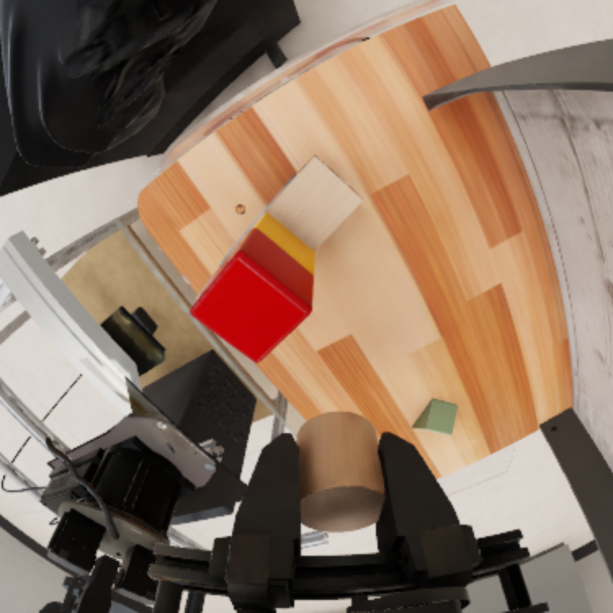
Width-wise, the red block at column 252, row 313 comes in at 3 cm.
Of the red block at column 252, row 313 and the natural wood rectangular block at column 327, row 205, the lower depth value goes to the red block.
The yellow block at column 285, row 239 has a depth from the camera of 14 cm.
